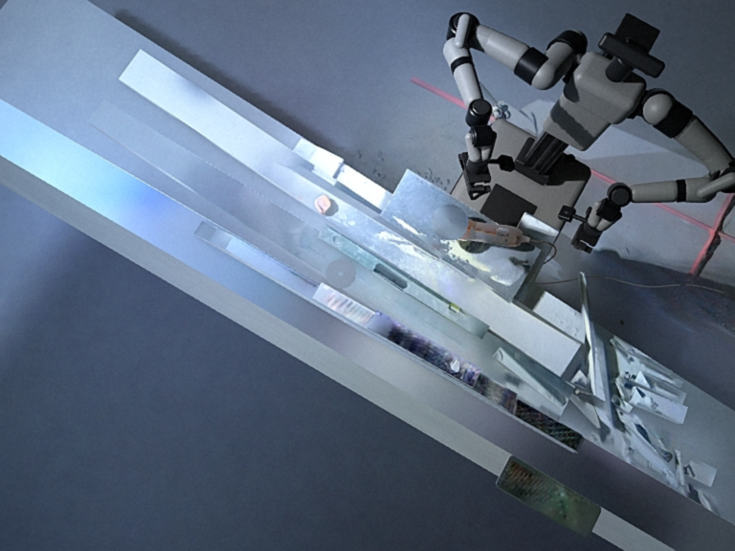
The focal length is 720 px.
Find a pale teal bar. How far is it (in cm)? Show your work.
Pixel: (451, 312)
Endpoints: (320, 231), (485, 334)
Size in pixels = sqrt((485 - 320)^2 + (334 - 231)^2) = 195 px
True size ≈ 61.8 cm
Distance from the camera = focal length * true size / size in pixels = 720 * 61.8 / 195 = 228.2 cm
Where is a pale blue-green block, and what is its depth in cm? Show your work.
Pixel: (538, 384)
Endpoints: (495, 351), (564, 404)
Size in pixels = sqrt((564 - 495)^2 + (404 - 351)^2) = 87 px
True size ≈ 26.7 cm
Distance from the camera = focal length * true size / size in pixels = 720 * 26.7 / 87 = 221.0 cm
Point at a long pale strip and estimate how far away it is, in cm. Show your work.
Pixel: (379, 239)
Endpoints: (128, 65), (571, 360)
Size in pixels = sqrt((571 - 128)^2 + (360 - 65)^2) = 532 px
True size ≈ 175.3 cm
Distance from the camera = focal length * true size / size in pixels = 720 * 175.3 / 532 = 237.2 cm
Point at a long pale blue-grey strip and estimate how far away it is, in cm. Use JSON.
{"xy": [269, 264], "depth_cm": 194.1}
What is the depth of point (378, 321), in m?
1.884
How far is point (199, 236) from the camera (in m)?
1.986
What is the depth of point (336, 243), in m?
2.319
